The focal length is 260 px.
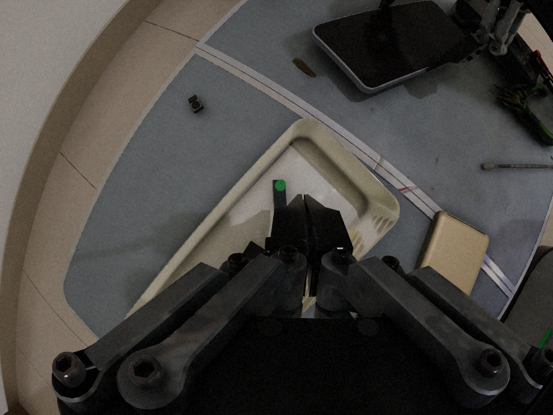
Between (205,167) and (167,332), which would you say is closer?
(167,332)

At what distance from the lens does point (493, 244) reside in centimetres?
18.7

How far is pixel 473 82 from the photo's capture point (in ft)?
0.613

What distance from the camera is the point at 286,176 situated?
0.636 feet

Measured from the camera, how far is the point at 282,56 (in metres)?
0.197

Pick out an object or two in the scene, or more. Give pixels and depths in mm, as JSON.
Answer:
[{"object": "phone", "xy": [360, 40], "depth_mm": 170}, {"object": "grey metal spudger", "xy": [532, 166], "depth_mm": 179}]

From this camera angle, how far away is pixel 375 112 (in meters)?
0.193

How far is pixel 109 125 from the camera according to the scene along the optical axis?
18.79 inches

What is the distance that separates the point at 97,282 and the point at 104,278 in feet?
0.043

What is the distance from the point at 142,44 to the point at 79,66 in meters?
0.164

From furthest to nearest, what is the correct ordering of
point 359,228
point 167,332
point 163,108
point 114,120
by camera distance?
point 114,120
point 163,108
point 359,228
point 167,332

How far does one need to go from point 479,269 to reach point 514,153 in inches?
5.24

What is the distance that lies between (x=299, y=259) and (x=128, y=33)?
70.7 cm

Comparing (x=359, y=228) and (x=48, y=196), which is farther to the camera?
(x=48, y=196)

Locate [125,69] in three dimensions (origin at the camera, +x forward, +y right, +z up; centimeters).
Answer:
(47.6, -36.3, 32.9)

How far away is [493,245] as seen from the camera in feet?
0.613

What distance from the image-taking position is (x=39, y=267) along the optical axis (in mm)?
492

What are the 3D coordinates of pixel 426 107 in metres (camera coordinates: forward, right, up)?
(0.190, 0.135, 0.090)
